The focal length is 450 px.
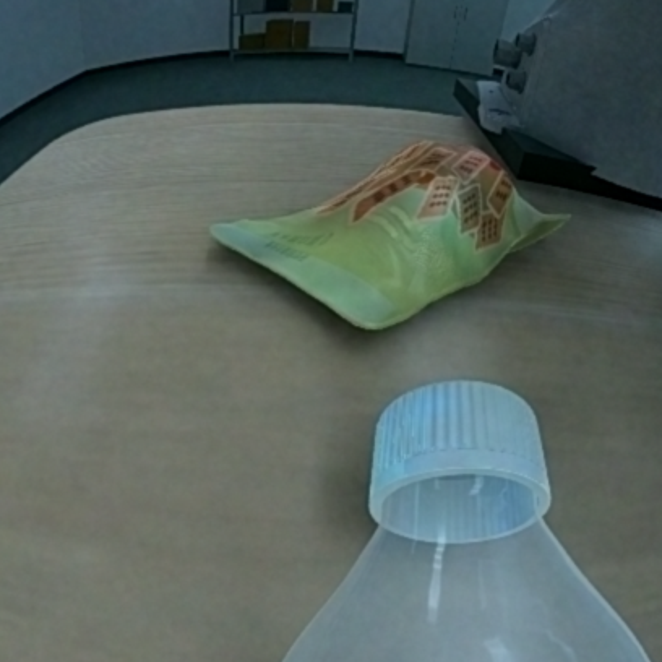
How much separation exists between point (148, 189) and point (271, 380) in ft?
0.50

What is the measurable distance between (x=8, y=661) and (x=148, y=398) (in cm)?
8.2

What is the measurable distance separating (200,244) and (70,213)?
9.4cm

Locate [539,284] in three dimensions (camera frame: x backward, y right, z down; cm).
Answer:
(-16.5, 8.2, -2.0)

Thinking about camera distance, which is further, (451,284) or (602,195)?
(602,195)

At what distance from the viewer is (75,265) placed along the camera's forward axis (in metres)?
0.17

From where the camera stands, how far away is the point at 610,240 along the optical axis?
19.9 centimetres

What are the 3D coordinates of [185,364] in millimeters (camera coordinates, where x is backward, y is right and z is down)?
(-132, -44, 9)

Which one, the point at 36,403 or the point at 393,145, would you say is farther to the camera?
the point at 393,145

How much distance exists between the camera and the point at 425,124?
1.005 feet

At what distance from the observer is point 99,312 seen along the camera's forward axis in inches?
5.88

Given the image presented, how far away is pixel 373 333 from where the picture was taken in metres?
0.14

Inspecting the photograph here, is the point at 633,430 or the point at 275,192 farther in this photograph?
the point at 275,192

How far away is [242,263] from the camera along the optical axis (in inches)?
6.62

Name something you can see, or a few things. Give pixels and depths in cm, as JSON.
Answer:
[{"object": "green snack bag", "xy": [456, 236], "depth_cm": 14.7}]

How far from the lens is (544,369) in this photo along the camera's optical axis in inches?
5.19

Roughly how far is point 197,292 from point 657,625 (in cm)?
17.4

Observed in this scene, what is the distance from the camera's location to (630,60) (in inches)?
7.24
